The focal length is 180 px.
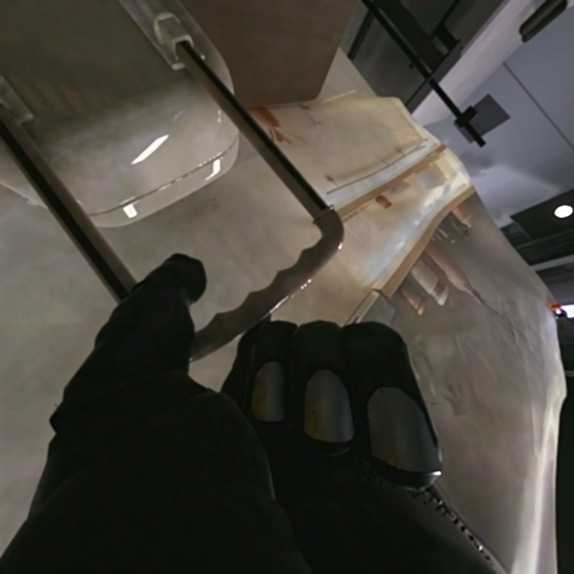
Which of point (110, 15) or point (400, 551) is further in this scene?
point (110, 15)

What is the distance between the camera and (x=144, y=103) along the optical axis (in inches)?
4.70

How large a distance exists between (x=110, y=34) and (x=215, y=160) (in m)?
0.088

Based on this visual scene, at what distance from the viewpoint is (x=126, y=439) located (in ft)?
0.091

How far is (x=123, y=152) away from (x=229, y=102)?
81 millimetres

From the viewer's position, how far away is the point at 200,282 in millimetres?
80

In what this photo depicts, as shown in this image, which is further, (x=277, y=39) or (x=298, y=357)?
(x=277, y=39)

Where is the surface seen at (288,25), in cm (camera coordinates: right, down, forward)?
(0.4, -54.6, 36.6)

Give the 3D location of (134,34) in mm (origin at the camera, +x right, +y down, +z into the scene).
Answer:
(-108, -179, 124)

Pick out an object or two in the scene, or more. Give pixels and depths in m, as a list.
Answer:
- suitcase [106,102]: 0.114 m

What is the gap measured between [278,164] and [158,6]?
13.8 centimetres

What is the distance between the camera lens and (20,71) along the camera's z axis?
0.352ft

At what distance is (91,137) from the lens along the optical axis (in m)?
0.112

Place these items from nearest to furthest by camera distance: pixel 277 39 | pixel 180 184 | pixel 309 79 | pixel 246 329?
pixel 246 329 → pixel 180 184 → pixel 277 39 → pixel 309 79

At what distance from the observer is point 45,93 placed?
10.8 centimetres

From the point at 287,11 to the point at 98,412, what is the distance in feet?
2.129

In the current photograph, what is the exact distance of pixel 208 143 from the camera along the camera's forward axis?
0.507 ft

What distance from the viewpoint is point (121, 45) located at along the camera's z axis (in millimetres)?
122
